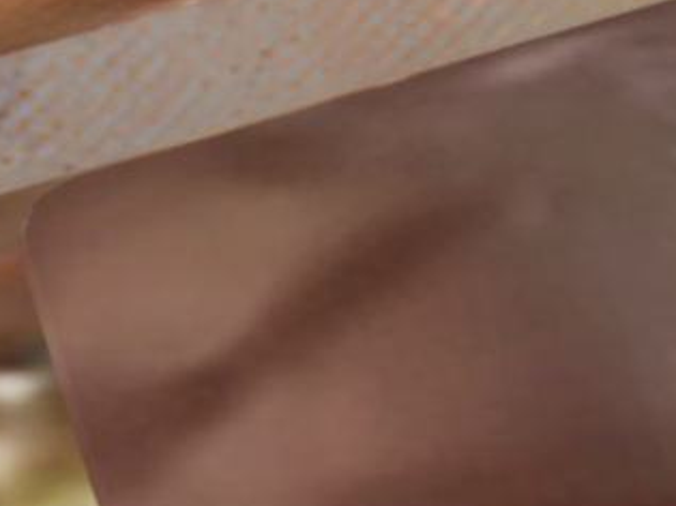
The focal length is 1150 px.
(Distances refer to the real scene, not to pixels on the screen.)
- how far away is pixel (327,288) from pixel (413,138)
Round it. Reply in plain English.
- The straight-line distance between pixel (413,138) and pixel (327,288) is 1 inch.
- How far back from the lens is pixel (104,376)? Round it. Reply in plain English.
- The depth of pixel (104,376) is 4 inches.
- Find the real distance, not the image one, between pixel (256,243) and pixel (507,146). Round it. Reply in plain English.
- Pixel (256,243) and pixel (507,146) sit about 1 inch from each other.
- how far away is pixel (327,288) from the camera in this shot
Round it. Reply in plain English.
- From the look of it, pixel (327,288) is 4 inches from the camera.
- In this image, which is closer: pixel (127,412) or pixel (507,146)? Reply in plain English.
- Of pixel (127,412) and pixel (507,146), the shallower in depth is pixel (127,412).
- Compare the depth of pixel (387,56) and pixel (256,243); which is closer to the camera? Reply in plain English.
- Out of pixel (387,56) and pixel (256,243), closest to the camera is pixel (256,243).
